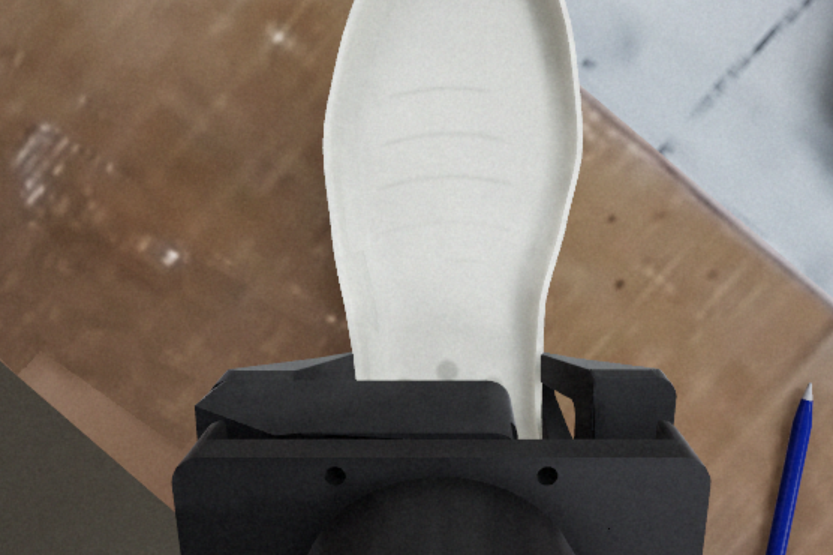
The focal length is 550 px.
How much do I need to move up or down, in my own frame, to center the gripper on the blue pen? In centimeters, please. Round it. Write numbers in words.
nine centimetres down
How far does the hand need to go straight ahead to be even with the blue pen? In centimeters, please. Round it. Write numbers in words.
three centimetres
If I wanted my jaws lined up with the blue pen, how far would I slide sideways? In centimeters, please. Round it. Write numbers in words.
sixteen centimetres right
